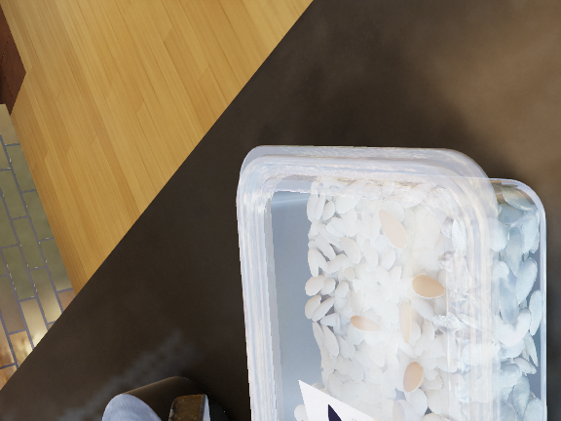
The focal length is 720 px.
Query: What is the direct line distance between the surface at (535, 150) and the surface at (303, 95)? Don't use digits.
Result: Fourteen centimetres
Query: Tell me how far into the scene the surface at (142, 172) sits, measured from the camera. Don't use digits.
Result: Two hundred five centimetres
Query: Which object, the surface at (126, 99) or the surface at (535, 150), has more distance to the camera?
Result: The surface at (126, 99)
